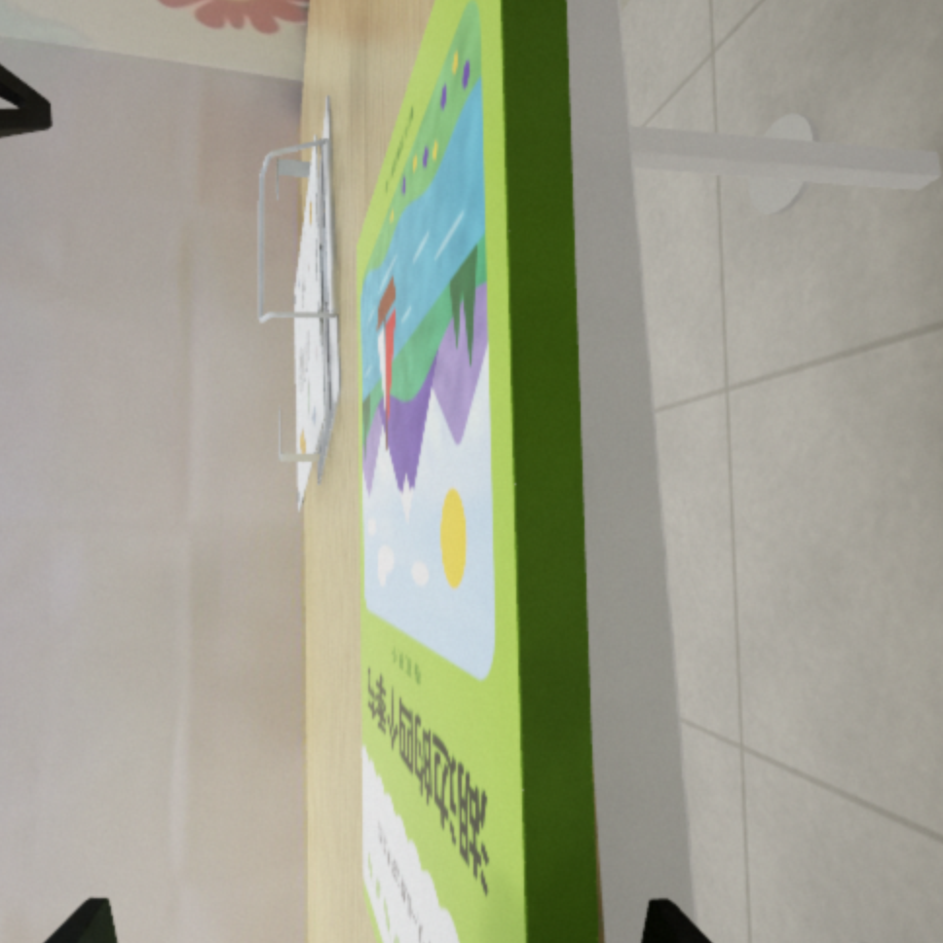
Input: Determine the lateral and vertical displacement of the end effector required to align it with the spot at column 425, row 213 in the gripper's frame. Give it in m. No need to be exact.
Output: The sideways and vertical offset from the gripper's axis to the spot at column 425, row 213 is 0.01 m right and 0.10 m up.
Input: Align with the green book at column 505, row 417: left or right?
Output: It's right for the green book at column 505, row 417.
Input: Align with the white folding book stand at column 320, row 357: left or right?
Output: It's left for the white folding book stand at column 320, row 357.
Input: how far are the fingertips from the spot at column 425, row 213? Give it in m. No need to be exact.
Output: 0.13 m, roughly.
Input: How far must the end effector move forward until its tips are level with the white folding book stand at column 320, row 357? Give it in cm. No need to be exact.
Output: 35 cm along the approach axis.
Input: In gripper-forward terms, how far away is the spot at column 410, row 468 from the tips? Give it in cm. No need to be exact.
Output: About 7 cm.
